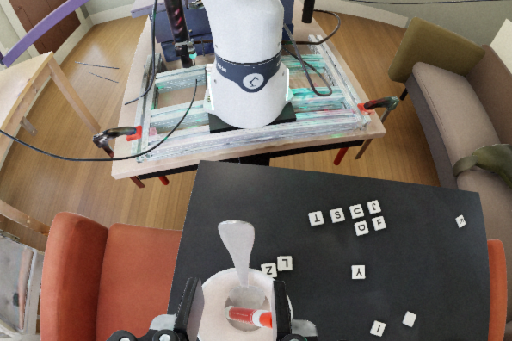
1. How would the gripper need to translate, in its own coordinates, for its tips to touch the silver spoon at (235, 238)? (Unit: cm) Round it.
0 cm to the left / 1 cm up / 4 cm forward
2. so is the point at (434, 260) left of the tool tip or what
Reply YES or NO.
NO
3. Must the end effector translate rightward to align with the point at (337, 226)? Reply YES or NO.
YES
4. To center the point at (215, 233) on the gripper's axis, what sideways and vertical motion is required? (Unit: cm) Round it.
5 cm to the left / 8 cm down
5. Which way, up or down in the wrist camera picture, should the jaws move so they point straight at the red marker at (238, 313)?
down
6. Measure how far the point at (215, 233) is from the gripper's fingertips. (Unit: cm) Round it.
21 cm
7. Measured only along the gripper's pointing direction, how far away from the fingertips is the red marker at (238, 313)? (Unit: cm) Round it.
7 cm
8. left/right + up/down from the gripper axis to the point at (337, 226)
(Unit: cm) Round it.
13 cm to the right / 8 cm down
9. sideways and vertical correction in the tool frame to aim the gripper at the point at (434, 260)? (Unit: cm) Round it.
30 cm to the right / 12 cm down
